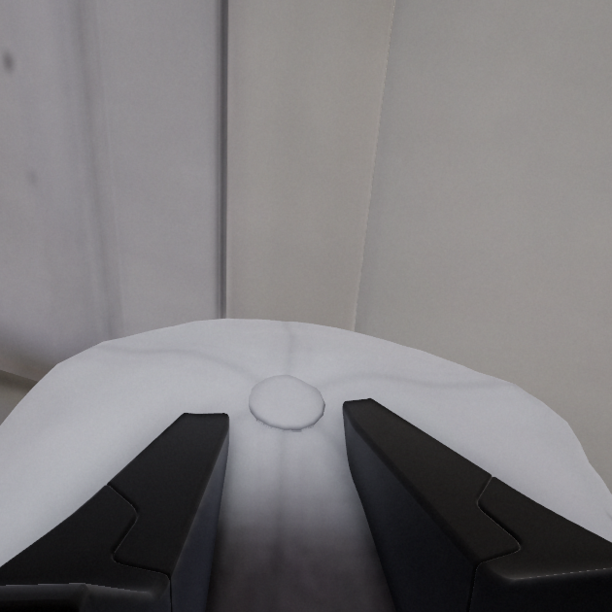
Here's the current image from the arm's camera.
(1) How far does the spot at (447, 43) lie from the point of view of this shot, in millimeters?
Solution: 252 millimeters from the camera.
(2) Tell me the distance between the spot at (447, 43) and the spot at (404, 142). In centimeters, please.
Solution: Roughly 3.9 centimeters.
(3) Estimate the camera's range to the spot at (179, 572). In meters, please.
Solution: Depth: 0.062 meters.
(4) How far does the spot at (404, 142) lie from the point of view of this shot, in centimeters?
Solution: The spot at (404, 142) sits about 27.4 centimeters away.
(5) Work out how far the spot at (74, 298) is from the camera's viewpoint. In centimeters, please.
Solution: Looks like 39.0 centimeters.
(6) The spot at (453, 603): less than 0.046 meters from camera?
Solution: No
